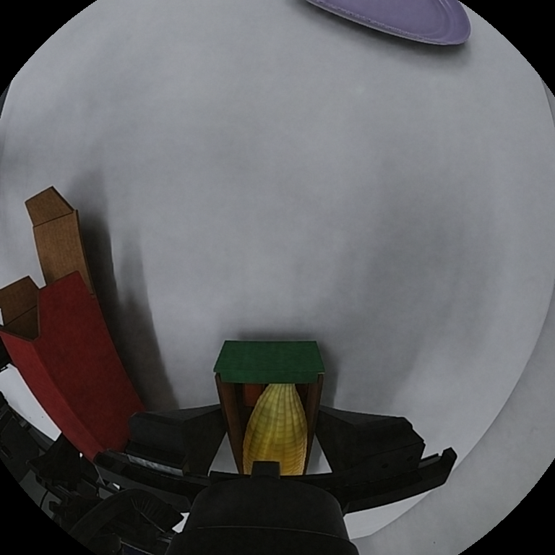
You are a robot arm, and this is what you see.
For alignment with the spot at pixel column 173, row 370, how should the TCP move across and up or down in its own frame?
8.1 centimeters left, 2.0 centimeters up
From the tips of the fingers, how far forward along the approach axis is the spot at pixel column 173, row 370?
1.1 centimeters
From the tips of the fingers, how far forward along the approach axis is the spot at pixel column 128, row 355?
0.9 centimeters
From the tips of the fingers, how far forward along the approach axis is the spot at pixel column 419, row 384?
1.9 centimeters
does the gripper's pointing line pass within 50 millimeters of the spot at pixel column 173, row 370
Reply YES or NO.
NO
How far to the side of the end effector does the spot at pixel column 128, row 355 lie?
12.5 centimeters left
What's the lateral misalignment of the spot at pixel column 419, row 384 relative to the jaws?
13.8 centimeters right
